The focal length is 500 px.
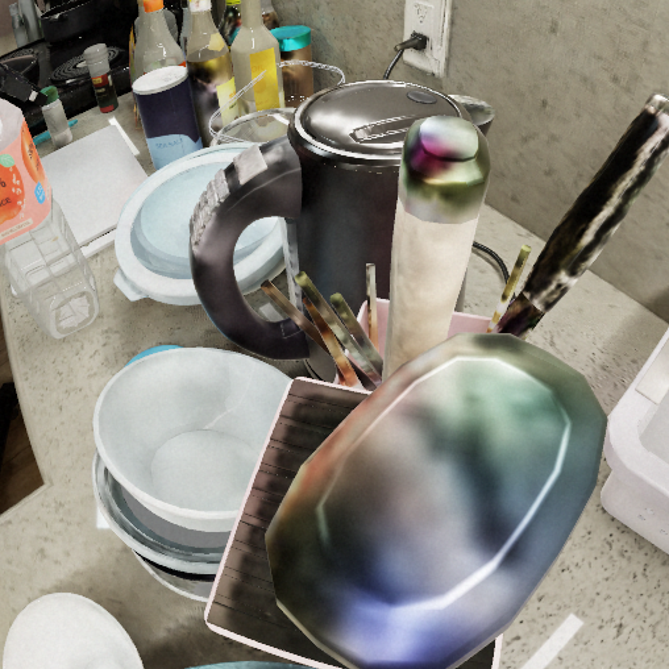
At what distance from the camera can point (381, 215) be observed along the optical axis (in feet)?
0.93

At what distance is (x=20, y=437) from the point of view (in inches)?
56.25

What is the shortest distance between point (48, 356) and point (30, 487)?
3.671 feet

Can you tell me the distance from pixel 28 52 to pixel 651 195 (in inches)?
64.66

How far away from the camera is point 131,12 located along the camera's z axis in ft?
3.86

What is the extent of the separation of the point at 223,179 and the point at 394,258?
25.1 centimetres

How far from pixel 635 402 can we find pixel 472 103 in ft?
0.78

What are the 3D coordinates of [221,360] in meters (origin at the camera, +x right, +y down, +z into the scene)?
(-0.086, 0.020, 0.373)

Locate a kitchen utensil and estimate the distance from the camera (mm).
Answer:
(397,531), 24 mm

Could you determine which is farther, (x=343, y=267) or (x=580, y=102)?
(x=580, y=102)

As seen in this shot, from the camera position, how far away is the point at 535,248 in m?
0.54

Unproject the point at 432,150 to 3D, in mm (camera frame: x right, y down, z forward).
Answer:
(12, -23, 59)

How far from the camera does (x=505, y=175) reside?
0.54 meters

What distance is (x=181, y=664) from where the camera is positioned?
0.32 metres

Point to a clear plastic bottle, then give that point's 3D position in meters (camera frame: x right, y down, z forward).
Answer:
[11,175], at (-0.299, -0.125, 0.369)

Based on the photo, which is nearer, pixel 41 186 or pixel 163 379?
pixel 163 379

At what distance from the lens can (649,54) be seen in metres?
0.31

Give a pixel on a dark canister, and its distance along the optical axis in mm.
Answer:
[163, 133], 661 mm

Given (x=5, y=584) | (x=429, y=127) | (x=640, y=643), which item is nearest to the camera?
(x=429, y=127)

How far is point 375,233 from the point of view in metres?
0.29
